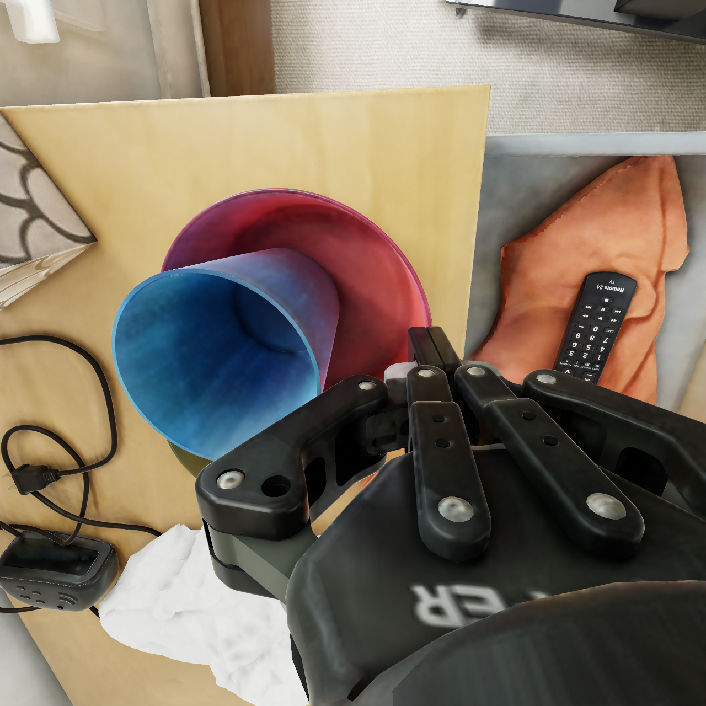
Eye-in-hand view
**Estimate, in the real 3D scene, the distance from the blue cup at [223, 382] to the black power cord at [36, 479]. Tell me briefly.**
About 28.4 cm apart.

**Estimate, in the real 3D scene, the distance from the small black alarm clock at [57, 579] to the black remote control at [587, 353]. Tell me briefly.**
About 56.9 cm apart.

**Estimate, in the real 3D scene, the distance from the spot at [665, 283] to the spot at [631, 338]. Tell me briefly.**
About 6.7 cm apart.

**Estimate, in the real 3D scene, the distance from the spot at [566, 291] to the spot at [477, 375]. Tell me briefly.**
About 38.4 cm apart.

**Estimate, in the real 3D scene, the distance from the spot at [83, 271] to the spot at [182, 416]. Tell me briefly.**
About 17.9 cm apart.

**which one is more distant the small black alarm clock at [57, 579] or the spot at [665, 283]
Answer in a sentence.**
The spot at [665, 283] lies farther out.

